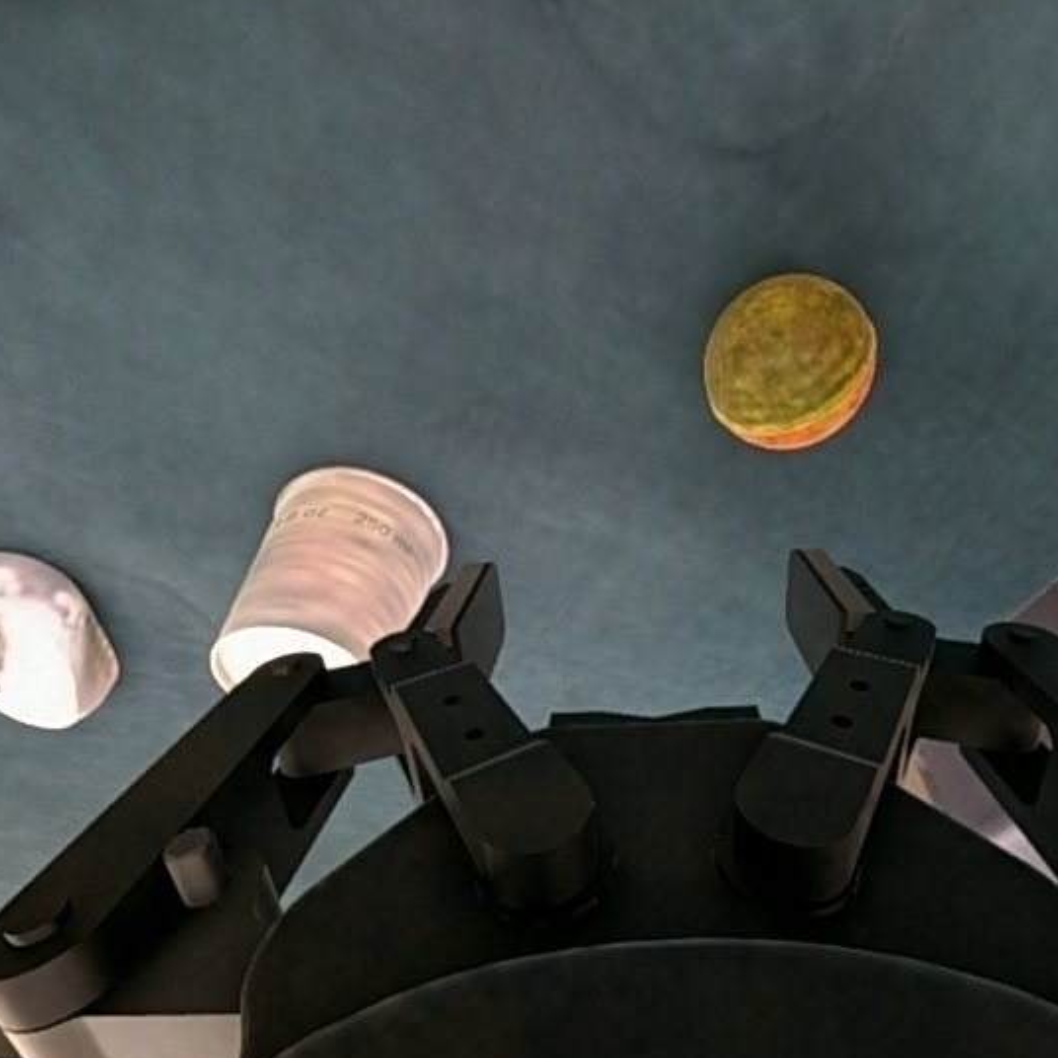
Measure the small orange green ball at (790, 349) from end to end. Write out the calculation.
Physical span ≈ 5.0 cm
Edge pixels: (790, 274), (790, 448)
Span in the image = 448 − 274 = 174 px
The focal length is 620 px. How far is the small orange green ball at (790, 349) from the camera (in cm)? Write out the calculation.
Depth = focal length × physical span / span in the image = 620 × 5.0 / 174 = 17.8 cm
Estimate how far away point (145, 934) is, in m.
0.07
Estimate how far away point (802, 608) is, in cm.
14.1
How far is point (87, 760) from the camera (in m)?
0.39
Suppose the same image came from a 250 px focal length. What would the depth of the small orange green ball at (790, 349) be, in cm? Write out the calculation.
Depth = focal length × physical span / span in the image = 250 × 5.0 / 174 = 7.2 cm
